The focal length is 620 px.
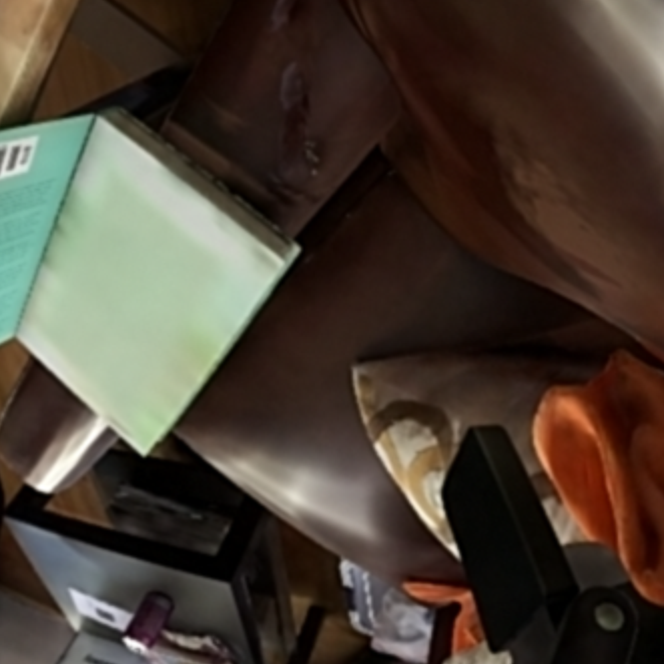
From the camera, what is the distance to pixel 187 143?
1.244ft

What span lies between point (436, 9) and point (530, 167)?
3.61 inches

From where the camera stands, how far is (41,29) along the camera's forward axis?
27.0 cm

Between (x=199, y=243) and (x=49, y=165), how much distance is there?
111 millimetres

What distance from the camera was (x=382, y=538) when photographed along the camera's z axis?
31.74 inches

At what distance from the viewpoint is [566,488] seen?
36.8 centimetres

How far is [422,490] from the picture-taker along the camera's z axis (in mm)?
571

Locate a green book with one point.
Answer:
(205,261)

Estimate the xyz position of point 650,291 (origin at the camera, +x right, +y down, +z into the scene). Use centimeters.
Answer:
(16.0, -1.5, 28.4)

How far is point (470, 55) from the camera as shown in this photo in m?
0.232

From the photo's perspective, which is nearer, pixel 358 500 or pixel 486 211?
pixel 486 211

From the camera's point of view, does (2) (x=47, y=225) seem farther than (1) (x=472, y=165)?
Yes

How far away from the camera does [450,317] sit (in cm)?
59.1

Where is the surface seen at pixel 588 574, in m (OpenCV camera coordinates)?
(0.044, 0.039, 0.093)

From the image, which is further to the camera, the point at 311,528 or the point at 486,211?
the point at 311,528

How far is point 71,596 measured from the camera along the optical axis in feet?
4.365

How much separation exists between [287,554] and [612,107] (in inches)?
68.26

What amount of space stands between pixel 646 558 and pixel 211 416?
586mm
